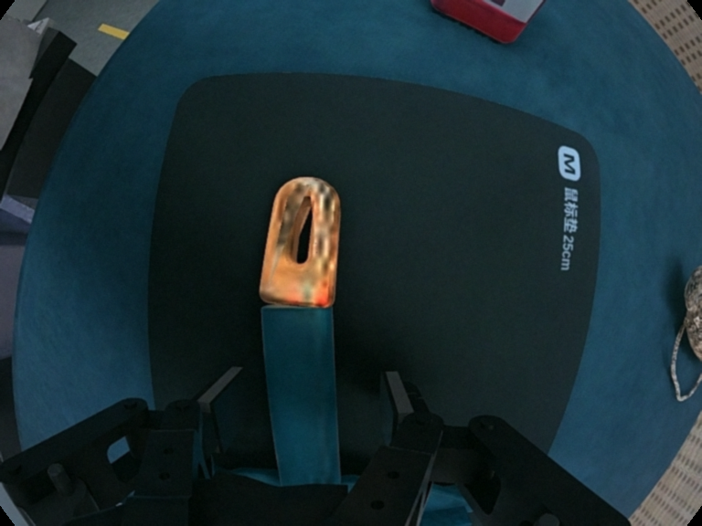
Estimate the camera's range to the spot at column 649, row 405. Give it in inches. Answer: 5.3 inches
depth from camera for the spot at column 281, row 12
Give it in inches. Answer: 4.9 inches
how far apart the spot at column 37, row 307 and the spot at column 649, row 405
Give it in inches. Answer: 19.8 inches
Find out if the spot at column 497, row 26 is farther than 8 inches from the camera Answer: no
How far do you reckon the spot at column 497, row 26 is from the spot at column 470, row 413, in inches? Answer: 8.3 inches
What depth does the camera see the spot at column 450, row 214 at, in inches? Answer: 5.0 inches
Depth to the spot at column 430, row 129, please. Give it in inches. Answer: 4.9 inches
